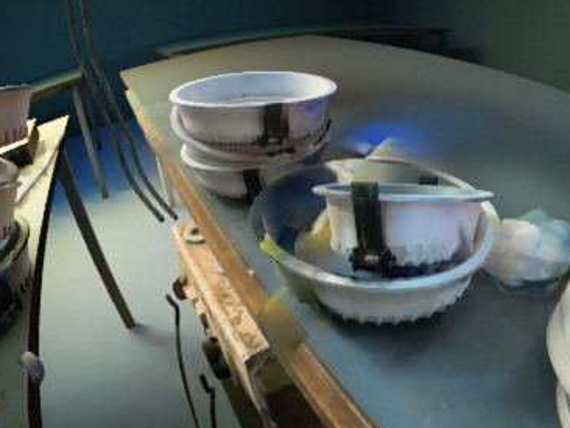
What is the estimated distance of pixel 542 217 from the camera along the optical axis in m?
0.273

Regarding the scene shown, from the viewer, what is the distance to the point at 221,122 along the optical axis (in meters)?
0.326

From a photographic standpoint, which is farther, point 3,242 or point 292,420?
point 3,242

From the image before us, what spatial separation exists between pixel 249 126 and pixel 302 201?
8.2 centimetres

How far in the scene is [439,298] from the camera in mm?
217

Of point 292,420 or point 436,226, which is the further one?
point 292,420

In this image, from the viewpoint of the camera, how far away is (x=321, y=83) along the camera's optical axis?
0.406 metres

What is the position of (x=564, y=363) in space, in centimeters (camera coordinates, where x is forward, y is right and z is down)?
(15.7, 15.5, 8.2)

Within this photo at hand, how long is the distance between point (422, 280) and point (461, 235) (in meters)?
0.036

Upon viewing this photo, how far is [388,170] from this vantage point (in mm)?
344

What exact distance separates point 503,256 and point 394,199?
14.2cm

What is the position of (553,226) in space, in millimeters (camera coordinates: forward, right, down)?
(261, 226, 7)

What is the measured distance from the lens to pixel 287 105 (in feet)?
1.033

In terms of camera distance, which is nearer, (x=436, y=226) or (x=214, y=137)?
(x=436, y=226)

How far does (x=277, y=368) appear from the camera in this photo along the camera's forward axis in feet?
0.852

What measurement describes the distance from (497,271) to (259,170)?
23.0 cm

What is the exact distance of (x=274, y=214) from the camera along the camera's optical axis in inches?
12.08
